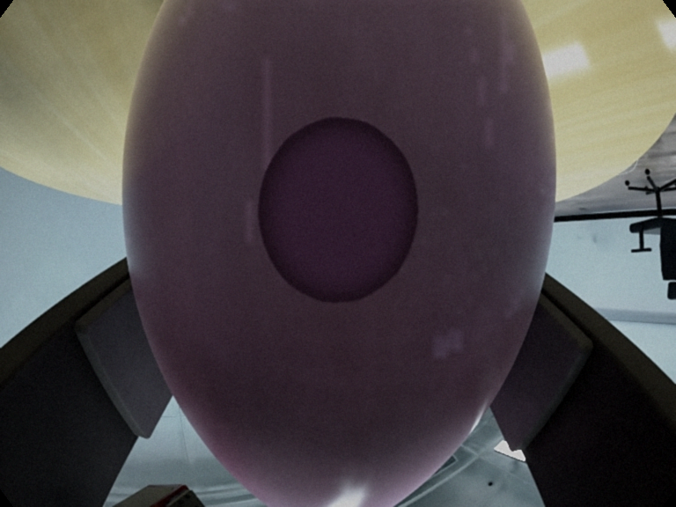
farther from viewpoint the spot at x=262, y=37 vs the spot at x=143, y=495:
the spot at x=143, y=495
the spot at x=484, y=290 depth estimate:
20 millimetres
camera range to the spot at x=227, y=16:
16 millimetres
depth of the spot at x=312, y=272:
19 millimetres
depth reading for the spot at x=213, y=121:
17 millimetres
